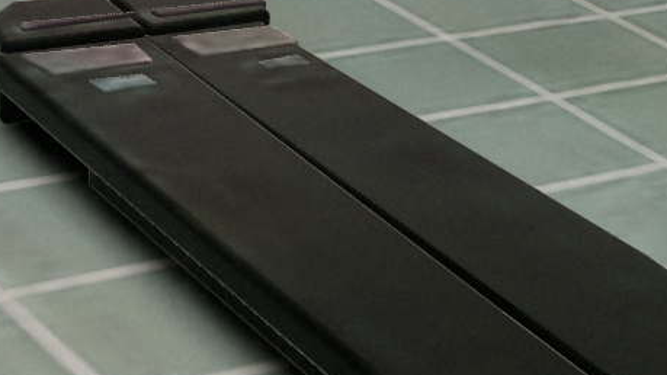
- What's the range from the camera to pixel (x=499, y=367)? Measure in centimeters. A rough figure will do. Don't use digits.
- Twenty-nine centimetres.
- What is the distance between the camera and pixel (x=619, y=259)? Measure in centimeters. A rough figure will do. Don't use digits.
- Thirty-three centimetres.
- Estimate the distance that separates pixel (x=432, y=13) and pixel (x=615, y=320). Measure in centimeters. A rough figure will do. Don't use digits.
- Eighteen centimetres.
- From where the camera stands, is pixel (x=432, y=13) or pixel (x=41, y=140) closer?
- Pixel (x=41, y=140).
